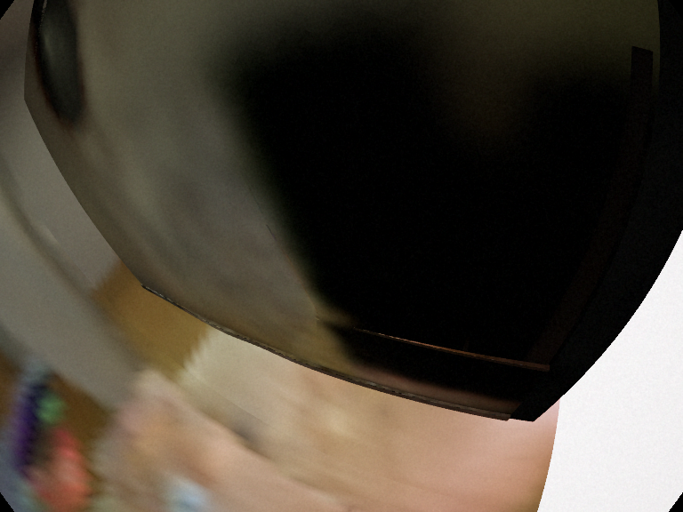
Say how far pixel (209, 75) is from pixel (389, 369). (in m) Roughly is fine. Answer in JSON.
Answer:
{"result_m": 1.30}
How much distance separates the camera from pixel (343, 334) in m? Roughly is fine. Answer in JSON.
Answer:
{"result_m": 1.17}
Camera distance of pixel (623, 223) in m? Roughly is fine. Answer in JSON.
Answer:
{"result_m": 0.35}
